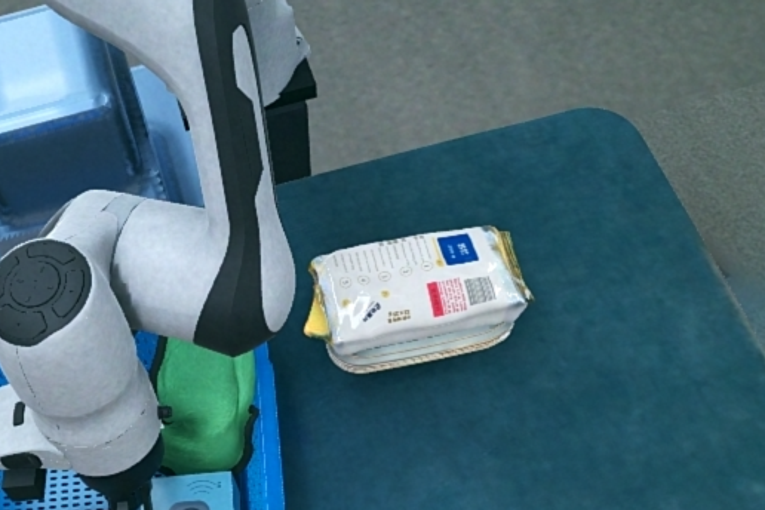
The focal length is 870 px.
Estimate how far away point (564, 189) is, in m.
1.010
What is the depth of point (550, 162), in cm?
102.7
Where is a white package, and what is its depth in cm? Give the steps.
Pixel: (469, 289)
Edge pixels: (311, 308), (518, 267)
Span in pixels = √((518 − 311)² + (308 − 267)²) = 211 px
Actual span ≈ 21.1 cm
Distance = focal length × actual span ÷ span in pixels = 870 × 21.1 ÷ 211 = 87.0 cm
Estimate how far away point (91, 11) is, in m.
0.486
